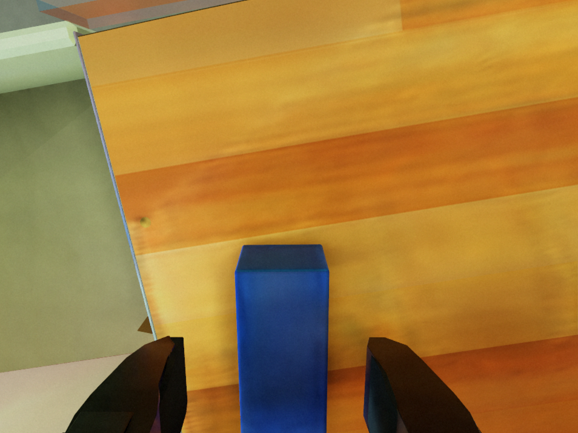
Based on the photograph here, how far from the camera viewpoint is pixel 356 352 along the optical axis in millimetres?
184

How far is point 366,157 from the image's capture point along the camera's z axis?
0.166 m

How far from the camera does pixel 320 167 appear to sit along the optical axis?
0.548ft

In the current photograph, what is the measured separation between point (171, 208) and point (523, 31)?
0.133 metres

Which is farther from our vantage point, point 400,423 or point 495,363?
point 495,363

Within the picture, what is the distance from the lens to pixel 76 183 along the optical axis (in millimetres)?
260

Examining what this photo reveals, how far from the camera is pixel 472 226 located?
17.2cm

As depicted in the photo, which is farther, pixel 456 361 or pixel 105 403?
pixel 456 361

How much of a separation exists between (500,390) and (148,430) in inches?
5.91

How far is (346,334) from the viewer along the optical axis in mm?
182

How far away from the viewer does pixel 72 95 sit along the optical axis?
24.9 cm

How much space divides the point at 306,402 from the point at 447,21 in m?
0.134

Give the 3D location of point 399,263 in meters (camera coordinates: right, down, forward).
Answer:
(0.041, 0.018, 0.175)

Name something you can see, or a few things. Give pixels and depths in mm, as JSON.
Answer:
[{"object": "blue block", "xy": [285, 389], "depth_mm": 154}]

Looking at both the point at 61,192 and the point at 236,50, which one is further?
the point at 61,192

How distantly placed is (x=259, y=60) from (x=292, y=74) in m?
0.012

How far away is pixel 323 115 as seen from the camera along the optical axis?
163 millimetres

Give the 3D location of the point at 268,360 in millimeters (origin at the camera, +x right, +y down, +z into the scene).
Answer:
(-7, 47, 151)
